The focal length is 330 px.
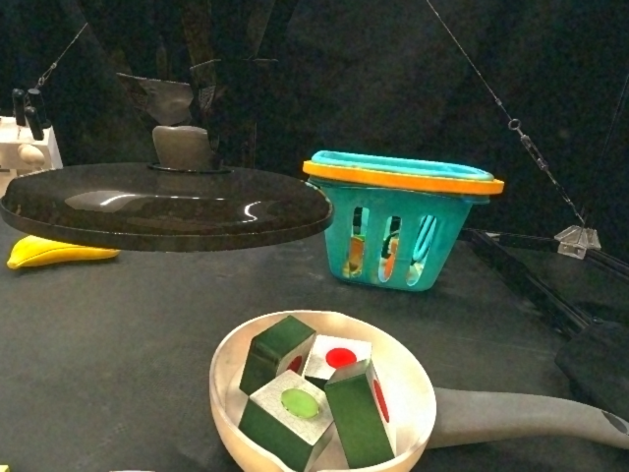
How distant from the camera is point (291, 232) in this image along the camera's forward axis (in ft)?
0.32

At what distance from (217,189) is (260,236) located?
0.02 metres

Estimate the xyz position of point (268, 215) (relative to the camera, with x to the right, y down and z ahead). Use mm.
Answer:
(-13, -6, 96)

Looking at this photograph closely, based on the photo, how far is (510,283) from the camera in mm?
409

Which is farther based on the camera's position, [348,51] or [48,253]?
[348,51]

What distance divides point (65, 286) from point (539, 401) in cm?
36.1

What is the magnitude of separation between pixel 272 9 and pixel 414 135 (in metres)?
0.52

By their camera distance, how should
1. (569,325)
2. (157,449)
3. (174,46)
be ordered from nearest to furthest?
(174,46) < (157,449) < (569,325)

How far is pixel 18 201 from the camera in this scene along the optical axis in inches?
3.44

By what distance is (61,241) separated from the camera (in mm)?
81

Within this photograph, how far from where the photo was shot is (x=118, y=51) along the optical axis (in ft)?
0.39

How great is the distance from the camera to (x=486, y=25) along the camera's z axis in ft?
1.70

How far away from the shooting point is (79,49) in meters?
0.63

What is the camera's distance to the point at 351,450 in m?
0.14

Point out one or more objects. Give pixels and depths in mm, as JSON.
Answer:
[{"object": "cream oval knob", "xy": [24, 149], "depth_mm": 468}, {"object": "black round toy pot lid", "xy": [200, 189], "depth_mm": 95}, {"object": "toy sushi slice", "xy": [355, 424], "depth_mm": 139}, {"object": "teal basket", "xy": [457, 194], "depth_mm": 290}]

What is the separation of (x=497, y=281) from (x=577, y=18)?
429 millimetres

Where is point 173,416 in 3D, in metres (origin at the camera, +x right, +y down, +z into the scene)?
(-0.075, 0.096, 0.175)

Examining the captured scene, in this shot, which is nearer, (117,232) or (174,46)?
(117,232)
